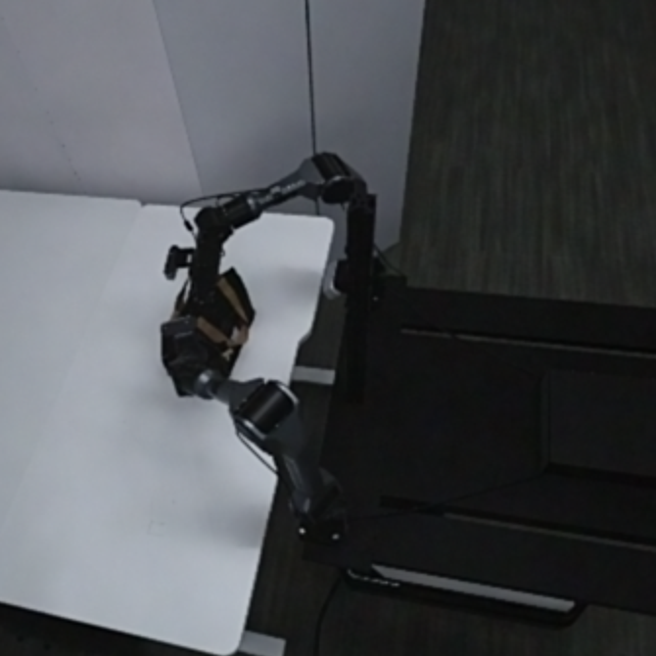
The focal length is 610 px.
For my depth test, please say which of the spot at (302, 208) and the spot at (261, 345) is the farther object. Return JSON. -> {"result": "spot at (302, 208)"}
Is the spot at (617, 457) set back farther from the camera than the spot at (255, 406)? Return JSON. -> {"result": true}
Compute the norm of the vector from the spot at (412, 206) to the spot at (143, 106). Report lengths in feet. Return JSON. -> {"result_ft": 4.9}
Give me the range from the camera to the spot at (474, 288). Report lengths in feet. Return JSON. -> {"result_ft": 8.5}
